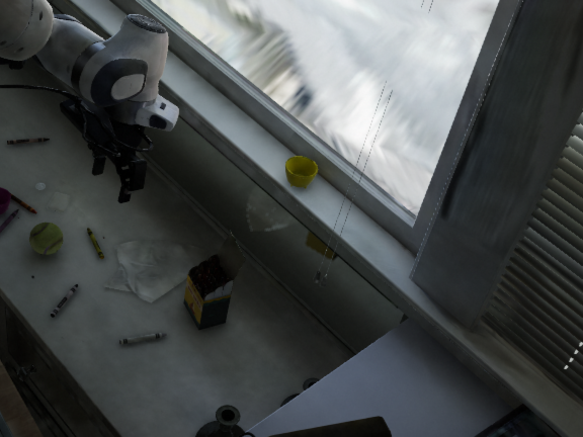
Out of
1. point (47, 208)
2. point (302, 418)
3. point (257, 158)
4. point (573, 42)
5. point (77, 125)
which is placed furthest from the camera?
point (47, 208)

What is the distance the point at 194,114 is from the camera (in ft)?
5.49

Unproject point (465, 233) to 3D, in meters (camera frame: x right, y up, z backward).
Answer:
(0.266, -0.022, -1.298)

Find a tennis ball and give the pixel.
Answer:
[43,239]

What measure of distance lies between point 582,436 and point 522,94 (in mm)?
521

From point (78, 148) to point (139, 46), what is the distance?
629 mm

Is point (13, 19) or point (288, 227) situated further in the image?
point (288, 227)

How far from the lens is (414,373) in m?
1.38

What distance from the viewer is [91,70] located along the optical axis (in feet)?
4.39

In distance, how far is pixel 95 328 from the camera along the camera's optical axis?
159.5 cm

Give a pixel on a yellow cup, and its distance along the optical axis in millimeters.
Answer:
(296, 173), 1571 millimeters

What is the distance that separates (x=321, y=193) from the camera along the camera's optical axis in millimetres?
1551

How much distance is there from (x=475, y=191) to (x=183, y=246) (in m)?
0.73

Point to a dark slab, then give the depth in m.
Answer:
(537,421), 1.286 m

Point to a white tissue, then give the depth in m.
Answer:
[152,275], 1.709 m

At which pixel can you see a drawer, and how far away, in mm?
(77, 420), 1637 mm

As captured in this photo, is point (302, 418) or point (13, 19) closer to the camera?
point (13, 19)

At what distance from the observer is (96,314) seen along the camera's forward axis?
162.0 cm

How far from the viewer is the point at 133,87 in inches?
54.73

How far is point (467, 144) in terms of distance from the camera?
1.23m

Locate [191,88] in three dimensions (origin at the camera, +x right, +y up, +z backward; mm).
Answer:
(-201, 262, -1716)

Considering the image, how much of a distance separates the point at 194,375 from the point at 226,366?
0.206 ft

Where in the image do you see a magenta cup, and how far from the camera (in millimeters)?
(3, 200), 1777 millimeters
